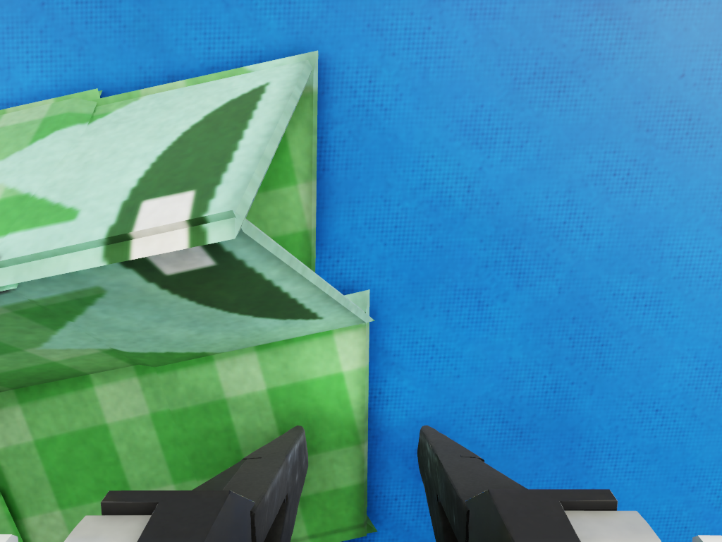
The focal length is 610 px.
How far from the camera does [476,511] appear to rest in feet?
0.411

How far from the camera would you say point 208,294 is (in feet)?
0.502

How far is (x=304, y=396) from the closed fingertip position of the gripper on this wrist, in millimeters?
25

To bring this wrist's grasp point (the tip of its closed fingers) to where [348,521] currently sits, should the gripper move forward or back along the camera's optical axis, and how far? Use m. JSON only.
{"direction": "forward", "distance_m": 0.019}

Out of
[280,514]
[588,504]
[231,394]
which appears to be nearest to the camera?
[588,504]

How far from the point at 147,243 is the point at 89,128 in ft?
0.218

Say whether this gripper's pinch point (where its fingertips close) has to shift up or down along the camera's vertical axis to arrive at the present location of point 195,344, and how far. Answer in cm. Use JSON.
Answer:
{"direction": "up", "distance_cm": 3.3}

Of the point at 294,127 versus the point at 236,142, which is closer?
the point at 236,142

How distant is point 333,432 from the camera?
8.04 inches

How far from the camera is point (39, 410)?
0.201 meters

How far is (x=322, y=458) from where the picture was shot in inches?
8.11

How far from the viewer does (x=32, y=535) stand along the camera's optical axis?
211 mm

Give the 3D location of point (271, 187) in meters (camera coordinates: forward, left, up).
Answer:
(0.186, 0.027, 0.025)

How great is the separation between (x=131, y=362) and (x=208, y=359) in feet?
0.078

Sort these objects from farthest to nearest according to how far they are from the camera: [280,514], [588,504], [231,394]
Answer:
[231,394]
[280,514]
[588,504]

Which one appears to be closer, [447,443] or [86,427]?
[447,443]

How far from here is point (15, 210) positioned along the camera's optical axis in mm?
142

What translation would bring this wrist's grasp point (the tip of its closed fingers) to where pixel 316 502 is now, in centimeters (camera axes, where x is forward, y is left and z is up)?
(1.7, 1.6, -2.4)

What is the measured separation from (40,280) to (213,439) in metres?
0.093

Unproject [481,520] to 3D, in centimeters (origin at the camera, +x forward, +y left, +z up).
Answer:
(12.1, -2.4, -4.9)

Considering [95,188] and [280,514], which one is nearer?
[95,188]

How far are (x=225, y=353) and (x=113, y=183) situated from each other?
0.240 ft

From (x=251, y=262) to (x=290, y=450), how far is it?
59mm

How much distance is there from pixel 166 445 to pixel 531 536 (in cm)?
13.8

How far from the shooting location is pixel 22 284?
13.0 centimetres

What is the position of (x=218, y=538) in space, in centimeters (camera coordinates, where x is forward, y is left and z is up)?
(11.0, 2.6, -4.8)

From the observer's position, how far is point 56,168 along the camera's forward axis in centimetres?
15.5
